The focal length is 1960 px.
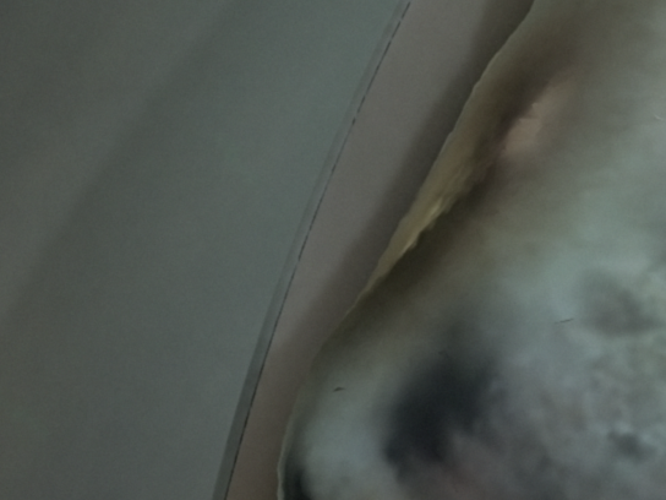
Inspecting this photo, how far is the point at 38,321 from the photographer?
0.844 m

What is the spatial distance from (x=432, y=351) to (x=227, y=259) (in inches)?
25.81

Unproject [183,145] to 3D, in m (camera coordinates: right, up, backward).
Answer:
(-0.064, 0.045, -0.848)

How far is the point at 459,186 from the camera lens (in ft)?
1.060

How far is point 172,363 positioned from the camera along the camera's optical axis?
0.960m

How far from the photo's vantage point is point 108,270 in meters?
0.862

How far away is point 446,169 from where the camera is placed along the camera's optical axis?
0.342 meters

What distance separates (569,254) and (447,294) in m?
0.024

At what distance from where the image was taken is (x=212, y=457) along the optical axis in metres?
1.061

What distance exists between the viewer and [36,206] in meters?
0.791

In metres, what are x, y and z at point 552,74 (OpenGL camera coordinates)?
(0.036, 0.029, -0.320)

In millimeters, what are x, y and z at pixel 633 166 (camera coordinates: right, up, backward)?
(44, 12, -284)

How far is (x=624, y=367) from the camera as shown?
26.4cm

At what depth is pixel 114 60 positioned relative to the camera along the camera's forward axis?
0.772m
